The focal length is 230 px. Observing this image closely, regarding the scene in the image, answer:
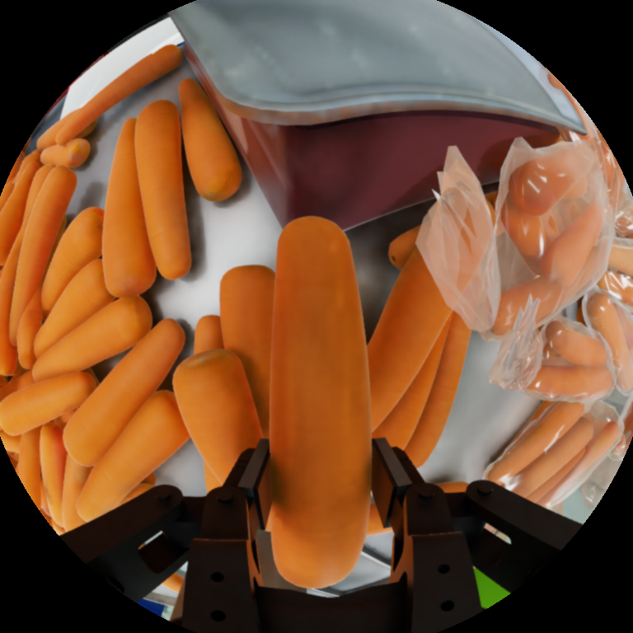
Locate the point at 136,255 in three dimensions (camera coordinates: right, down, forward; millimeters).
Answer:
(-119, -40, 119)

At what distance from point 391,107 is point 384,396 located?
0.457 feet

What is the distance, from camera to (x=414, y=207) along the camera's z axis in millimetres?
173

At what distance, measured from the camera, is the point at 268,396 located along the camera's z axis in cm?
14.0

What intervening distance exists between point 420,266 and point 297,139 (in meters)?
0.086

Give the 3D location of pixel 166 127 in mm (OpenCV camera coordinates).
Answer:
(-116, -146, 111)

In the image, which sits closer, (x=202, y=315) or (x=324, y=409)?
(x=324, y=409)

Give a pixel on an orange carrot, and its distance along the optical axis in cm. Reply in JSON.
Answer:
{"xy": [208, 399], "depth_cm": 9.7}

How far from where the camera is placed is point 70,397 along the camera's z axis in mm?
106

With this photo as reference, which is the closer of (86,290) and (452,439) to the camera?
(86,290)

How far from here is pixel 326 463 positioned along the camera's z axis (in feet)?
0.213

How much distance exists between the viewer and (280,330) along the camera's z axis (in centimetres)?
7.5

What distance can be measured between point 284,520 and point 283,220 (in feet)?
0.478

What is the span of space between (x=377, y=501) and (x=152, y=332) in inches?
6.63

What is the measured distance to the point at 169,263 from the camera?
0.128 m

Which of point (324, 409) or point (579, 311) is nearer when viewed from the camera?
point (324, 409)

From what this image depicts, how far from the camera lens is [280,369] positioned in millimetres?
74

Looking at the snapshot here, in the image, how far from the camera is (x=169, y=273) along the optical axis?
0.132 m
